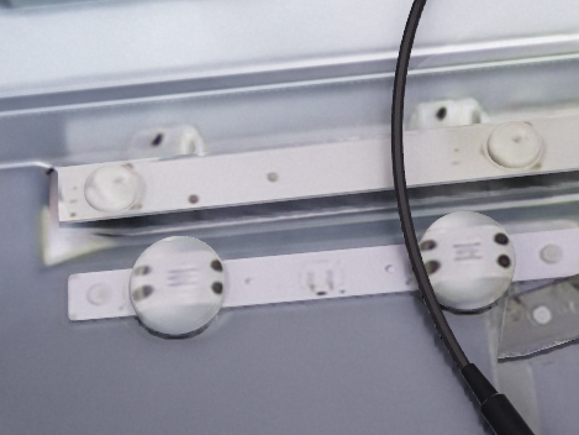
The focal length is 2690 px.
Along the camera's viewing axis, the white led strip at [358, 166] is 70.6cm out.
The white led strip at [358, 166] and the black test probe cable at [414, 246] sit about 3.8cm from each other.
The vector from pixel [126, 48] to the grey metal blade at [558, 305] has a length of 13.7cm.
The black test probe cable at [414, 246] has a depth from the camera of 67.8cm.
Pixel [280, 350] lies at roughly 67.8cm from the camera.
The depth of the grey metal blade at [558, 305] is 67.5cm.
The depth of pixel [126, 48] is 71.9cm.
